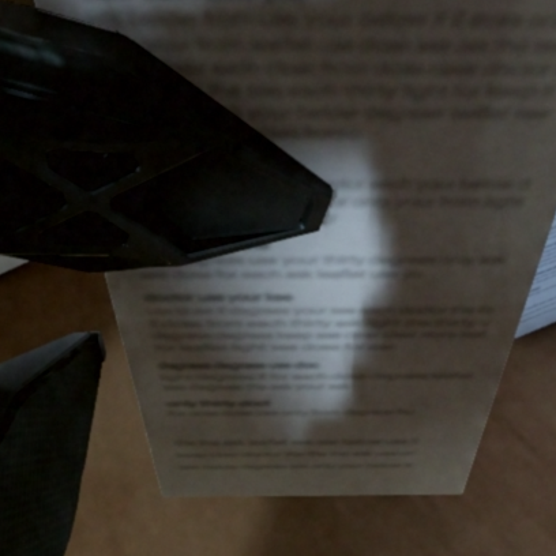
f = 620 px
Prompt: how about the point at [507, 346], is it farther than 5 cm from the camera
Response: yes

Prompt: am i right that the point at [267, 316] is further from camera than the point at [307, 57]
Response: yes

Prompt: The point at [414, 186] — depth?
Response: Approximately 7.9 cm.

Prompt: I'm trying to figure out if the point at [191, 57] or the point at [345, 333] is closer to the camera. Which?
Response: The nearer one is the point at [191, 57].

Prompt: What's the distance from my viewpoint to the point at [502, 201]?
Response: Somewhere near 8.1 cm.

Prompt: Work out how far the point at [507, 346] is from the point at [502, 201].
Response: The distance is about 2.8 cm.

